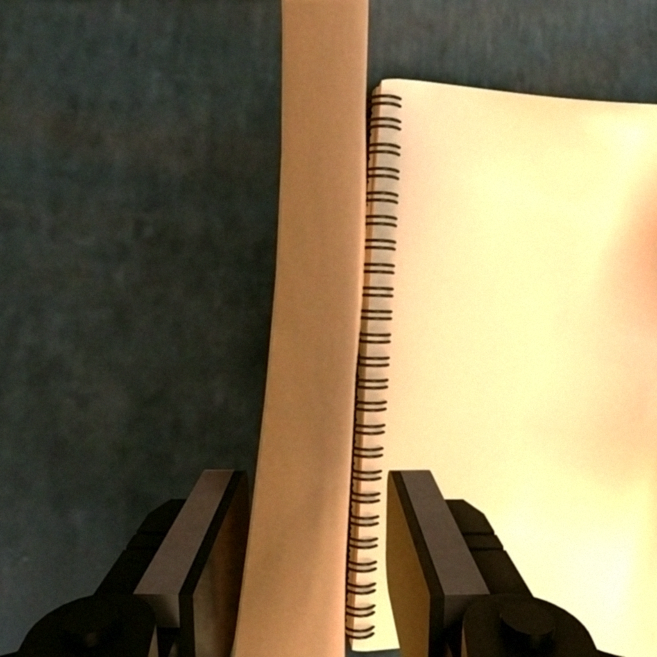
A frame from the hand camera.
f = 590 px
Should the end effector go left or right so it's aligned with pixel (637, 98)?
right
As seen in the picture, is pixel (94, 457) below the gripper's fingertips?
nope
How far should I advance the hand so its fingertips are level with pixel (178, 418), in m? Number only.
0.108
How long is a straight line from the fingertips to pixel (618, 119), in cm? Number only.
19.3
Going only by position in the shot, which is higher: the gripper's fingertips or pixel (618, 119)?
pixel (618, 119)
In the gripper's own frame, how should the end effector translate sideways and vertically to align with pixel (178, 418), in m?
left by 0.050 / down by 0.015
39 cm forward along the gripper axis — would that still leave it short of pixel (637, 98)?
nope
